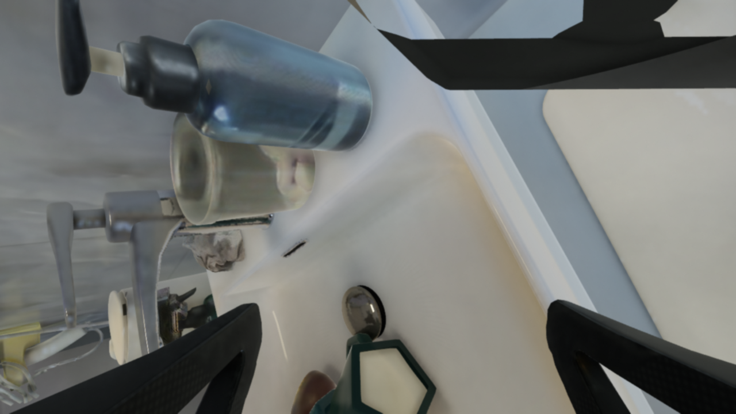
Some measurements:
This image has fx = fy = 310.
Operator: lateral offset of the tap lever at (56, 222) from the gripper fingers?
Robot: Should be 23.8 cm left.
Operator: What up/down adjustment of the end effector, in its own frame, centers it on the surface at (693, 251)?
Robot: The up/down offset of the surface at (693, 251) from the tool axis, in the gripper's own frame, is 3.0 cm down.
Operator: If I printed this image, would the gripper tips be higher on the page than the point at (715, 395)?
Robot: Yes.
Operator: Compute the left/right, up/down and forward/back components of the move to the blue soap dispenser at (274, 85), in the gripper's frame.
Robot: It's 6.3 cm left, 6.9 cm up and 10.2 cm forward.
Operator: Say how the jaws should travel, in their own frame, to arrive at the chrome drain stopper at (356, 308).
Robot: The TCP reaches the chrome drain stopper at (356, 308) after a tool-frame translation of 2.5 cm left, 17.8 cm down and 22.0 cm forward.
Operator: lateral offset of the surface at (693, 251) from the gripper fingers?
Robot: Should be 19.7 cm right.
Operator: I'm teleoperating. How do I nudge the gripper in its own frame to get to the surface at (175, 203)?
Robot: The hand-frame displacement from the fingertips to the surface at (175, 203) is 18.4 cm left, 2.9 cm down and 17.9 cm forward.
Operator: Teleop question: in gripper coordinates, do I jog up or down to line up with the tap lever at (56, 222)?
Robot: In the gripper frame, pointing straight at the tap lever at (56, 222) requires the gripper to move down.
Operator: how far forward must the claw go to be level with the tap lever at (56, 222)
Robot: 12.6 cm along the approach axis.
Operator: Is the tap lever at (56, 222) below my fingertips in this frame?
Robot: No.
